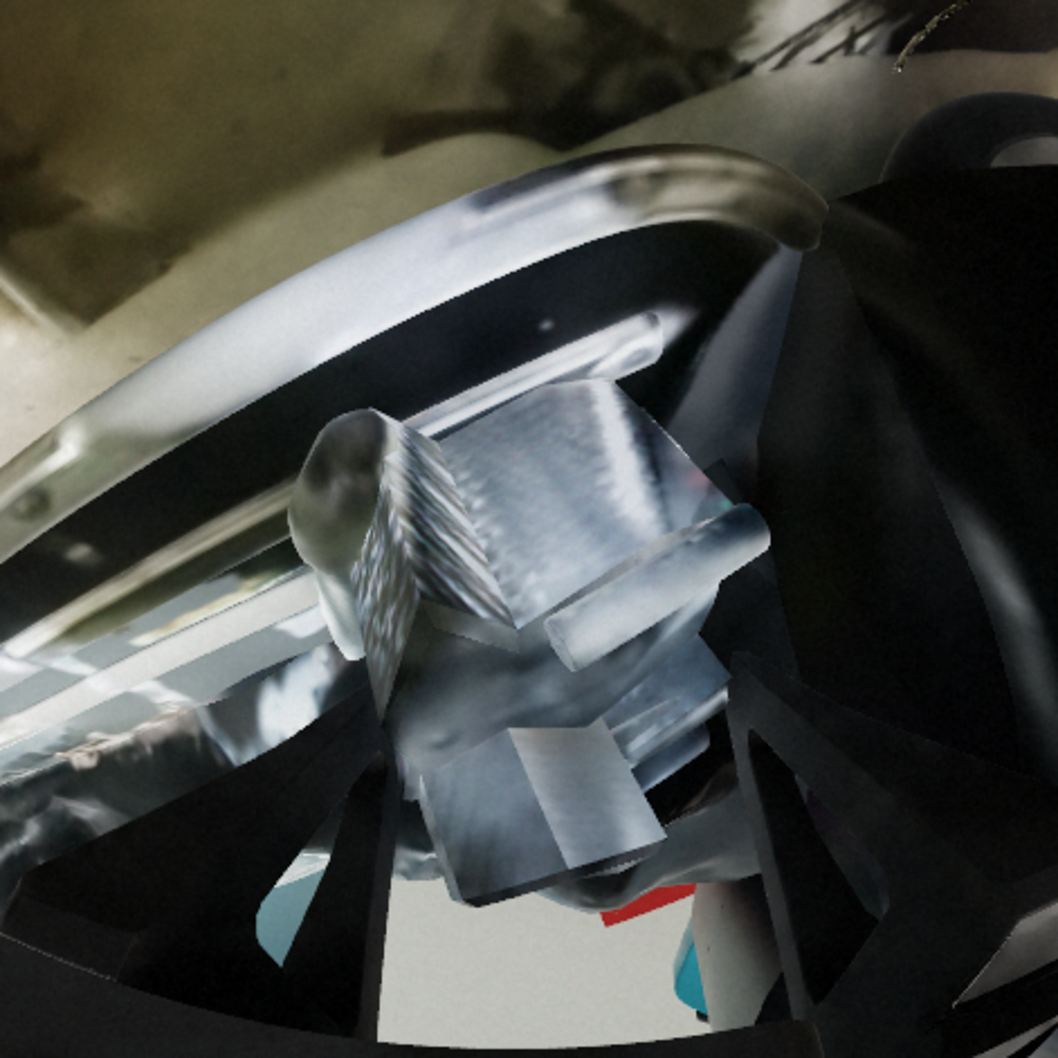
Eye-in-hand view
The span of the grey mechanical component from edge to edge is 58 mm.
The grey mechanical component lies at roughly 86 mm from the camera.
